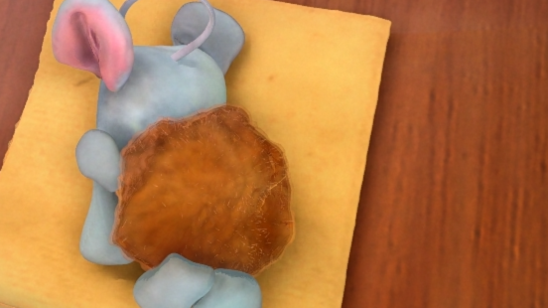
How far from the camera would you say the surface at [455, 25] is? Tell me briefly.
198 mm, roughly.
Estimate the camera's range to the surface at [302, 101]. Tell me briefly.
Maybe 189 mm.
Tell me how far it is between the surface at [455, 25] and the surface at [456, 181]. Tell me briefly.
Roughly 48 mm in a straight line.
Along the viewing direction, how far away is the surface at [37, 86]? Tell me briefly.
197 mm or so.
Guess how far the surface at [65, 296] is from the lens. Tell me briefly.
176 mm from the camera.
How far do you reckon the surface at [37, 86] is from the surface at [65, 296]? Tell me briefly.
My estimate is 64 mm.
